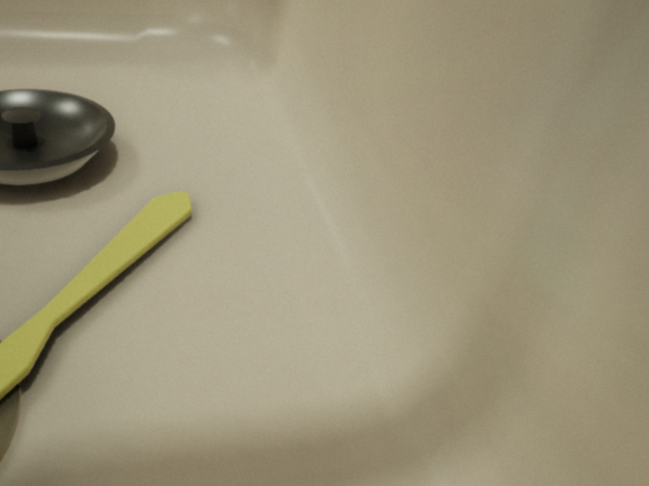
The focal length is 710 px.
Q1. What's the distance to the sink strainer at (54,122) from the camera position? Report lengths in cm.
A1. ~37.9cm.

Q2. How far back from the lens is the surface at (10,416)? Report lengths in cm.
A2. ~23.0cm.

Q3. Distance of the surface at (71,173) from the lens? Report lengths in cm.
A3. ~35.3cm.

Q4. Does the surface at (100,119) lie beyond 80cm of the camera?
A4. No.

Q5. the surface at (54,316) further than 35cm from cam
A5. No.

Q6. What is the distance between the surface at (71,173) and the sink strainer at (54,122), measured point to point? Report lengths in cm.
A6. ~4.3cm.

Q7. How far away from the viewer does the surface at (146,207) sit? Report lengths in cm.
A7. ~33.0cm.

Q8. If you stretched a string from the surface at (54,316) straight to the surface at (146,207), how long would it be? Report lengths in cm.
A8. ~8.2cm.

